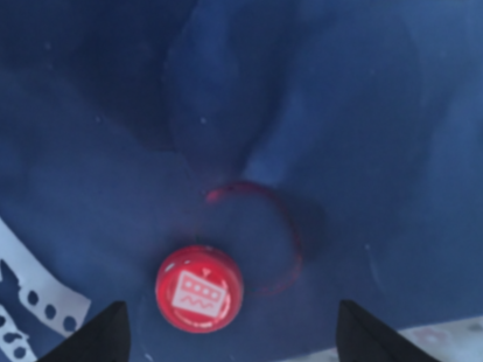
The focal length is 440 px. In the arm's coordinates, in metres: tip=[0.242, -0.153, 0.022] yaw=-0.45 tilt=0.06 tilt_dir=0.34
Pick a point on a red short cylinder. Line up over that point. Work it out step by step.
Red short cylinder: at (189, 296)
Going straight down, the gripper lands at: (222, 210)
Error right in the picture: about -0.014 m
Error up in the picture: about -0.030 m
Picture right, in the arm's axes = (cos(yaw), sin(yaw)) = (cos(-0.45), sin(-0.45)) = (0.900, -0.435)
Picture up, in the arm's axes = (-sin(yaw), cos(yaw)) = (0.435, 0.900)
Move = error right * picture right + error up * picture up = -0.014 * (0.900, -0.435) + (-0.030) * (0.435, 0.900) = (-0.026, -0.021) m
New position = tip + move = (0.242, -0.153) + (-0.026, -0.021) = (0.216, -0.174) m
Length of the move = sqrt((-0.026)^2 + (-0.021)^2) = 0.033 m
Lined up already (within 0.02 m)? 0.033 >= 0.02, so no
